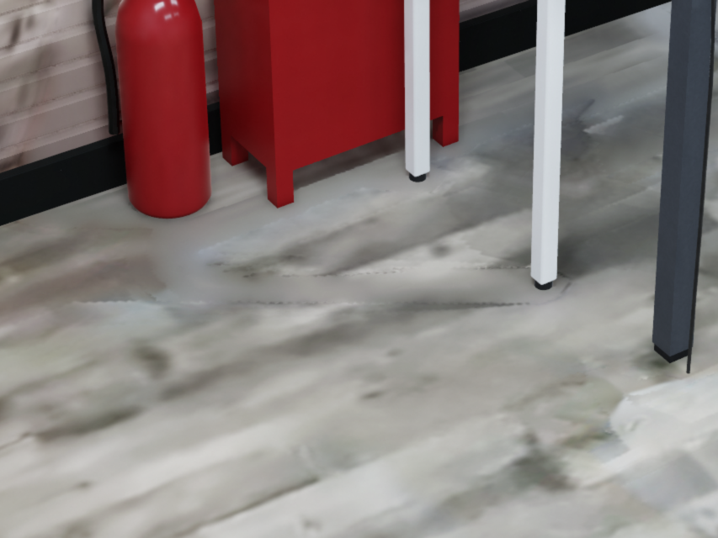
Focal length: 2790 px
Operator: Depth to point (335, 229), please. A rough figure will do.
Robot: Roughly 4.3 meters.
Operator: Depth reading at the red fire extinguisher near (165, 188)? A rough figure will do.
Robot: Maybe 4.3 meters.
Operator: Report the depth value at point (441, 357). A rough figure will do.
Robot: About 4.0 meters from the camera.
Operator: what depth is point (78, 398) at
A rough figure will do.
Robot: It's about 4.0 meters away.
